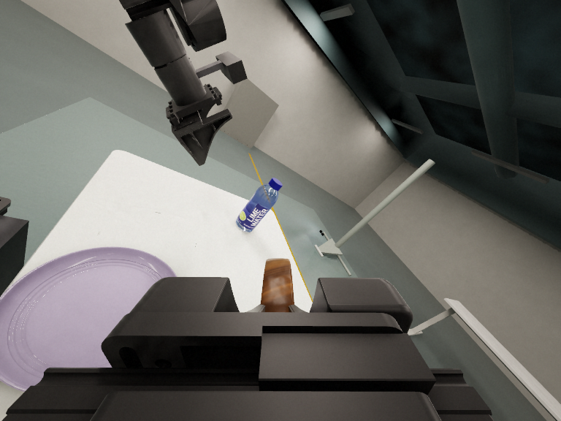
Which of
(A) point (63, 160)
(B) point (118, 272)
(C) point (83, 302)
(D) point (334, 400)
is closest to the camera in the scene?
(D) point (334, 400)

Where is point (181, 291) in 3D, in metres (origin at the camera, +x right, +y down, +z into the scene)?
(-0.024, 0.020, 0.046)

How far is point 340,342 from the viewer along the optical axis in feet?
0.117

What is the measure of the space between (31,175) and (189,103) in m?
1.565

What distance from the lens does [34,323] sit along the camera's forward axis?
0.756 ft

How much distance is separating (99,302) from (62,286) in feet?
0.172

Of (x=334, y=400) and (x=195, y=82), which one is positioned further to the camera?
(x=195, y=82)

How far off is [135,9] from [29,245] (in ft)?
4.157

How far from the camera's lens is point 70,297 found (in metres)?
0.266

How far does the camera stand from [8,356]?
0.657ft

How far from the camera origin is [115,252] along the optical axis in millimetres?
332

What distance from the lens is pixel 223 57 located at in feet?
1.051

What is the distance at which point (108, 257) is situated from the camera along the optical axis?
325 mm

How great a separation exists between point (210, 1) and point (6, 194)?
1535 mm

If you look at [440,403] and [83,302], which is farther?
[83,302]

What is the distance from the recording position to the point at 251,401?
2.7 centimetres

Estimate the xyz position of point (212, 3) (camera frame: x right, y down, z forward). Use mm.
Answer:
(-91, -279, 252)
